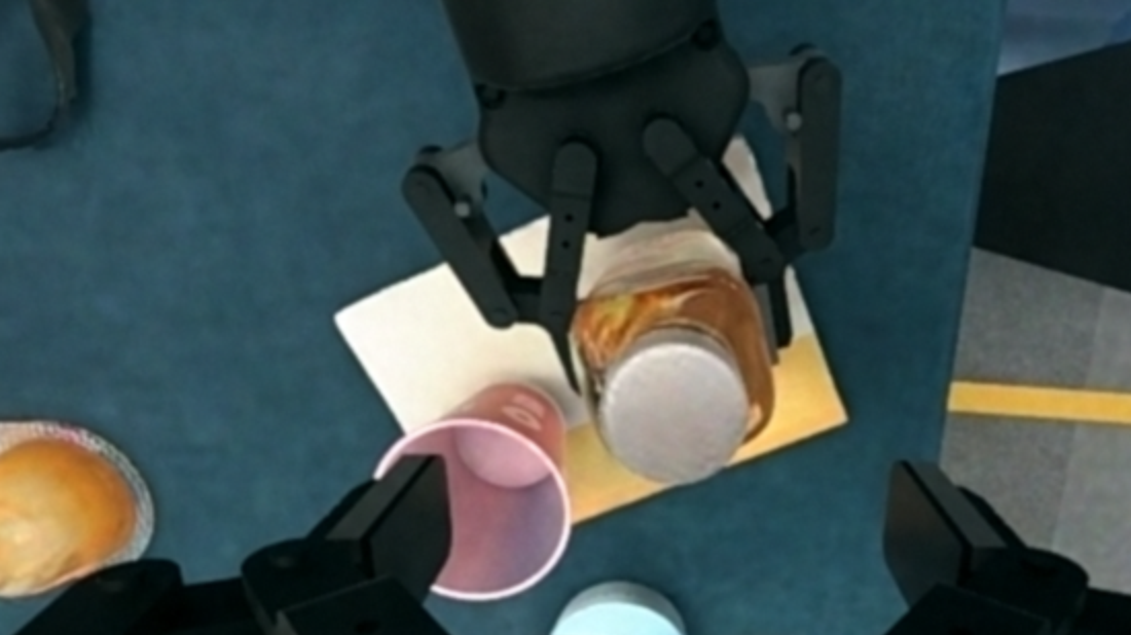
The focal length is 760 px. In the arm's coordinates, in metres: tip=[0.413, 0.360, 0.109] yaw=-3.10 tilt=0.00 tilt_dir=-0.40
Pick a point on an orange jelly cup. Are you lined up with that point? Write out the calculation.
Orange jelly cup: at (77, 496)
Going straight down, the gripper lands at: (670, 421)
Gap right in the image ~ -0.294 m
Gap up in the image ~ -0.098 m
Image right, in the arm's axes = (cos(yaw), sin(yaw)) = (cos(-3.10), sin(-3.10)) = (-0.999, -0.042)
Image up, in the arm's axes = (-sin(yaw), cos(yaw)) = (0.042, -0.999)
Move = gap right * image right + gap up * image up = -0.294 * (-0.999, -0.042) + (-0.098) * (0.042, -0.999) = (0.290, 0.110) m
New position = tip + move = (0.413, 0.360) + (0.290, 0.110) = (0.703, 0.470) m
Distance to move = sqrt(0.290**2 + 0.110**2) = 0.310 m
Lined up (within 0.02 m)? 0.310 >= 0.02, so no
